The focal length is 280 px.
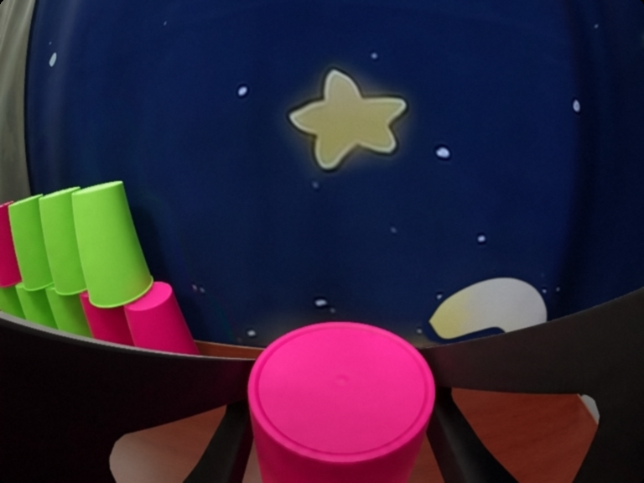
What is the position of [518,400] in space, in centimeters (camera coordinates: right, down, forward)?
(16.8, 13.5, 16.5)

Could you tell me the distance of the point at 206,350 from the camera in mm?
238

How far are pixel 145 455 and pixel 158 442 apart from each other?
16mm

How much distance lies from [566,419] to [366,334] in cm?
23.7

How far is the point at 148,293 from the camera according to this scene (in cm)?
18.1

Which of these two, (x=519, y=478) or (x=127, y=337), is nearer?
(x=519, y=478)

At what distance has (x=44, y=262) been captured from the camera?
16.4 cm

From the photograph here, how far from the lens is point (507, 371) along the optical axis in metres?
0.032

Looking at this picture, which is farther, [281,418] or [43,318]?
[43,318]

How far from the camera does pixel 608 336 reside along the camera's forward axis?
1.6 centimetres

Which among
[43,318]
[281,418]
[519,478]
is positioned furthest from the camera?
[43,318]

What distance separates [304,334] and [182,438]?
0.169m

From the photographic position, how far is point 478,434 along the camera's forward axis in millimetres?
145

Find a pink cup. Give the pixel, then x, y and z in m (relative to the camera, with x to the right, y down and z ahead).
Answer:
(318, 381), at (-0.001, 0.031, 0.056)

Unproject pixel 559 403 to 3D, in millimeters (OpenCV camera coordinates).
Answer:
(209, 143, 147)

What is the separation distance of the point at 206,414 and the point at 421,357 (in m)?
0.189

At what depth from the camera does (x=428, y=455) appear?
0.138 m

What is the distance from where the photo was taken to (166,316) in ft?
0.566
